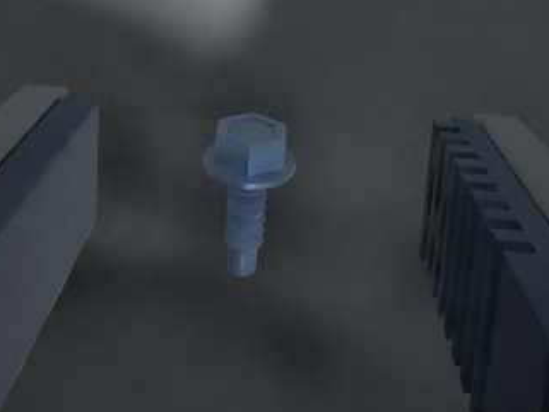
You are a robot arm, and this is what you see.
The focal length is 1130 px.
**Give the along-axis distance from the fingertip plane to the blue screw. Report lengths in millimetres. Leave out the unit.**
25

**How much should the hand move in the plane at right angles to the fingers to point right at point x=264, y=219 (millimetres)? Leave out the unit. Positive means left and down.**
1, 15

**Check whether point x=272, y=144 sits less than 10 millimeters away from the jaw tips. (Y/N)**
N.

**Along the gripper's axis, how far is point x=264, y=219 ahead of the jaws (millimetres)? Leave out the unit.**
31

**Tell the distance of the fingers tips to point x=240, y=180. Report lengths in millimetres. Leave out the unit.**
26

